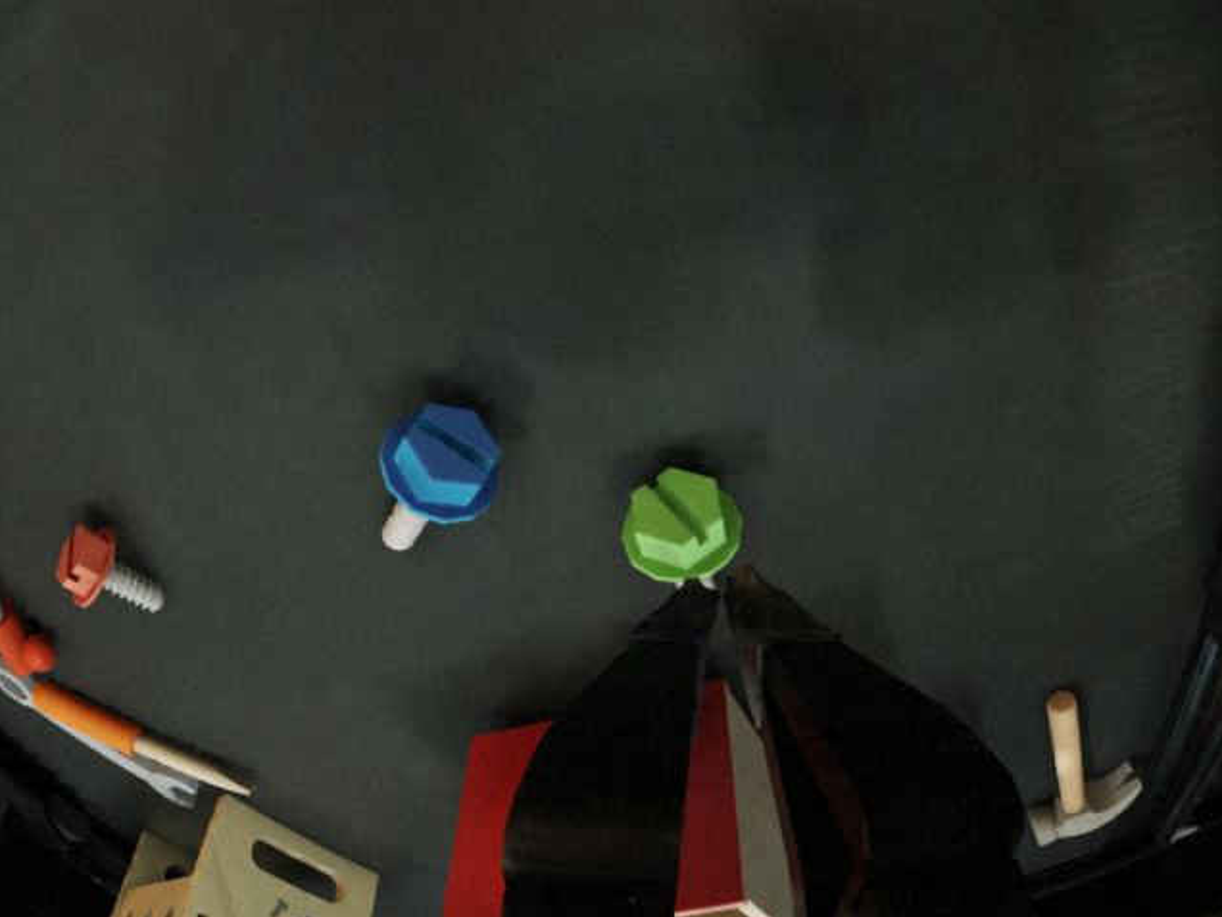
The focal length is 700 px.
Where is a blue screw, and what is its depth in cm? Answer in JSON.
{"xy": [446, 460], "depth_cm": 17.4}
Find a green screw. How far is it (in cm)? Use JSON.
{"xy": [656, 539], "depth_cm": 18.6}
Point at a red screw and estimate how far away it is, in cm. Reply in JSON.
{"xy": [75, 564], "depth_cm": 19.4}
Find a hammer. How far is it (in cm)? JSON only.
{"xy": [1048, 821], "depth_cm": 34.7}
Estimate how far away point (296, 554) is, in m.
0.228
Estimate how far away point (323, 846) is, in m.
0.383
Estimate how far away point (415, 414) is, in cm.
18.8
